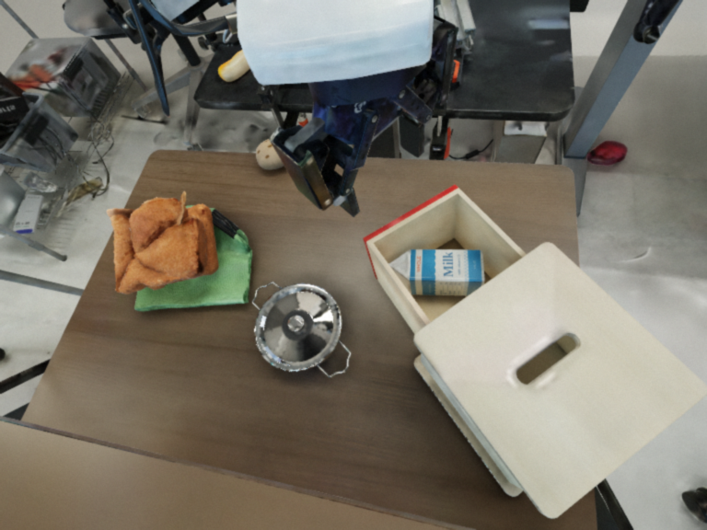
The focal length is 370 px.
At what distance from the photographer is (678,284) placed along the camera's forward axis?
106.7 cm

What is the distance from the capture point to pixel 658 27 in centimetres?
50.6

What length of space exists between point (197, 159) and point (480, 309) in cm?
48.9

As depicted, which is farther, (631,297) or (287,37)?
(631,297)

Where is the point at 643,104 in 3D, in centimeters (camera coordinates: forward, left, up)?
(134.2, -106.4, 58.8)

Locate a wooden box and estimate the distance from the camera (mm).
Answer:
[606,394], 266 mm

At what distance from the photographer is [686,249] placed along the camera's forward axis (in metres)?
1.104

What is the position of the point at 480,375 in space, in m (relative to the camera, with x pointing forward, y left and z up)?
(0.283, -0.098, -0.086)

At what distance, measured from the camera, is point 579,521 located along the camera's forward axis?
32.5 cm

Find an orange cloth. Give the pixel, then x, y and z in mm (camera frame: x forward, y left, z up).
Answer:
[162,256], at (421, 219, 10)

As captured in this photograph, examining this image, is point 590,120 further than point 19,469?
Yes

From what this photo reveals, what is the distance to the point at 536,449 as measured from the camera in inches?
10.17

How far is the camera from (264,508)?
0.254 meters

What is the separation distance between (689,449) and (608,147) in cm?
90.7

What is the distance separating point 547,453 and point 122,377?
0.457m

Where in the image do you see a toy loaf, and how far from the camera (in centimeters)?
(234, 71), 61.7 centimeters

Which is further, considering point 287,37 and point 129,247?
point 129,247

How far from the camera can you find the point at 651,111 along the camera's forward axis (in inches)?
52.15

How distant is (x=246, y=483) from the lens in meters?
0.262

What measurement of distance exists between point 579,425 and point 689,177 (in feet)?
4.548
